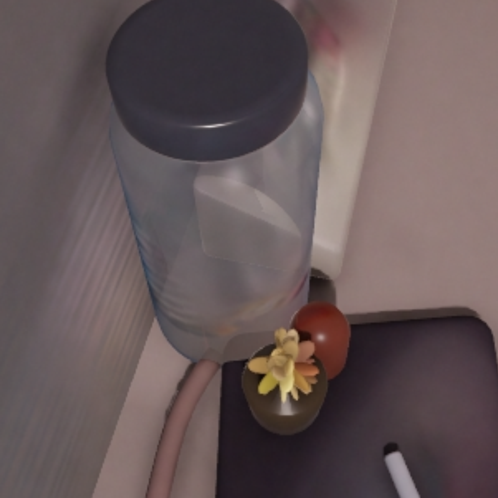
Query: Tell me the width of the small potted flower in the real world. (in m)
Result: Approx. 0.038 metres.
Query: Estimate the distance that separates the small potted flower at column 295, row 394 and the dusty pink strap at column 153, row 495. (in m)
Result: Approx. 0.082 metres.
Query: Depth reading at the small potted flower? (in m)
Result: Approx. 0.325 metres.
